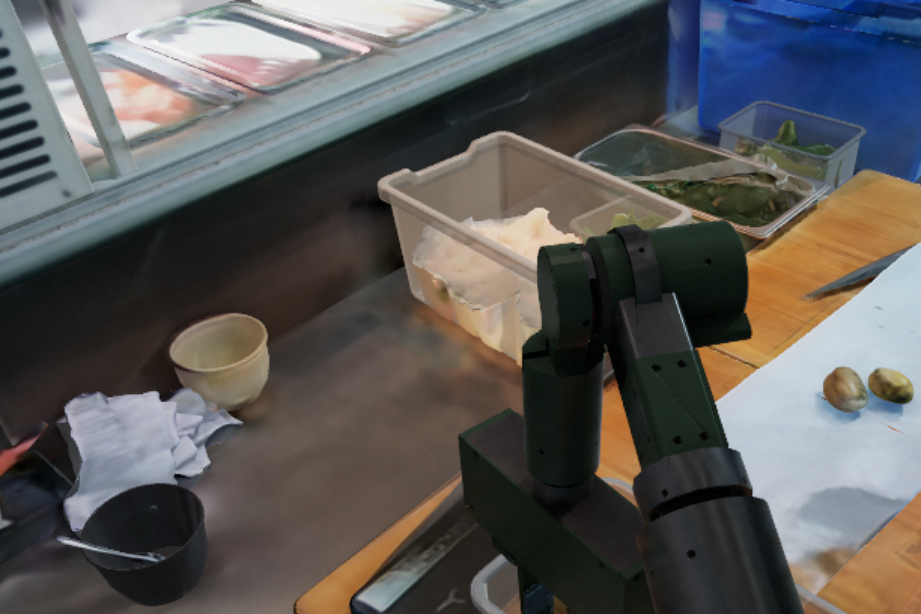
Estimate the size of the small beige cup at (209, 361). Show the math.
Real size ≈ 9.7 cm
Edge pixels: (168, 361), (269, 361)
Size in the image = 269 - 168 = 101 px
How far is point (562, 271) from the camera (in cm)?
42.4
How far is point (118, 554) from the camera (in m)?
0.744
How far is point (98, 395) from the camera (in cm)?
82.0
